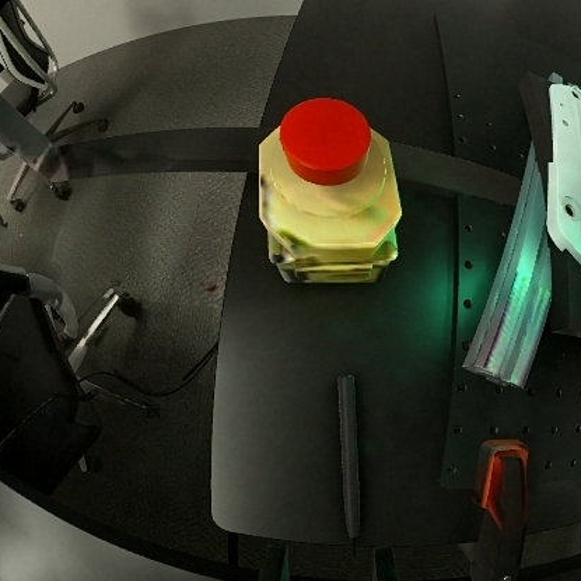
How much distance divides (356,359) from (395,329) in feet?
0.097

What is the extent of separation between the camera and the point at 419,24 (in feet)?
0.827

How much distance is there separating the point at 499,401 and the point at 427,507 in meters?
0.082

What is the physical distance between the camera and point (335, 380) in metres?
0.183

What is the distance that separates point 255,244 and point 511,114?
0.787 feet

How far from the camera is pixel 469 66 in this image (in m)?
0.220

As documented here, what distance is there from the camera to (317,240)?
0.441ft

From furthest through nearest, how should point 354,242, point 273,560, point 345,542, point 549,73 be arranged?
point 549,73 > point 345,542 > point 354,242 > point 273,560

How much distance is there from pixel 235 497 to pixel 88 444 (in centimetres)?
61.5

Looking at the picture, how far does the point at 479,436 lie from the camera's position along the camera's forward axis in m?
0.155

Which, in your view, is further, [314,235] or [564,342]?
[564,342]

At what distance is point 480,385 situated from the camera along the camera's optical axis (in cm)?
16.2

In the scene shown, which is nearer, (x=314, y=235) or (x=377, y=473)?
(x=314, y=235)

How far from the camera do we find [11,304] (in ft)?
2.137

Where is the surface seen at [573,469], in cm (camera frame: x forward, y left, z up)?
(13.7, -19.5, -12.0)

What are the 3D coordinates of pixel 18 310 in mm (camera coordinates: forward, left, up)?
(642, 711, -18)

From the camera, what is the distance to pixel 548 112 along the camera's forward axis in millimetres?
152
